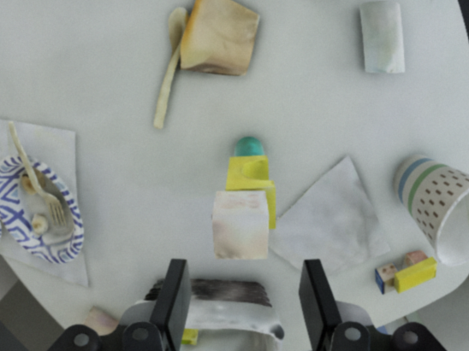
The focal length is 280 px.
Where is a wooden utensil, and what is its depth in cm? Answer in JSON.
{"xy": [180, 14], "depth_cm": 22.9}
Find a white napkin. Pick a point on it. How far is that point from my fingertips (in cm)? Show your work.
Where the fingertips would meet: at (245, 271), depth ≈ 11.9 cm
White napkin: at (311, 232), depth ≈ 31.3 cm
Ahead = object depth - fingertip depth = 31.3 - 11.9 = 19.4 cm
Right of the fingertips ≈ 7.8 cm
Down from the fingertips ≈ 2.9 cm
Distance = √(ahead² + right² + down²) = √(19.4² + 7.8² + 2.9²) = 21.1 cm
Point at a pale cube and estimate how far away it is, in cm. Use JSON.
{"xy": [243, 230], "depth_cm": 13.8}
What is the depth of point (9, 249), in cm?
33.3
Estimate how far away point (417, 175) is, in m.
0.245
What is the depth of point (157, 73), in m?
0.252
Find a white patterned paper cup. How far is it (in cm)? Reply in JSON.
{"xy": [461, 207], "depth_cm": 23.7}
